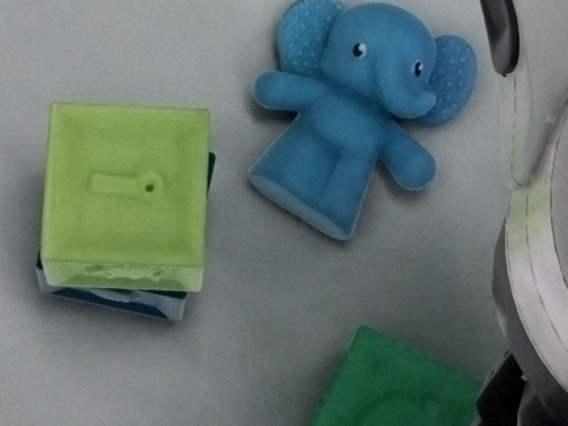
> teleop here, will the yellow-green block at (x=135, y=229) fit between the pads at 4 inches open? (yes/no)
yes
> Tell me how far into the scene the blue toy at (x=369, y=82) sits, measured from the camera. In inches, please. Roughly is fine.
From the lens, the blue toy at (x=369, y=82) is about 32 inches away.
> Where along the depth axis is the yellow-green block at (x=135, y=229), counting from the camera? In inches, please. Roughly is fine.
Measured from the camera, the yellow-green block at (x=135, y=229) is 29 inches away.
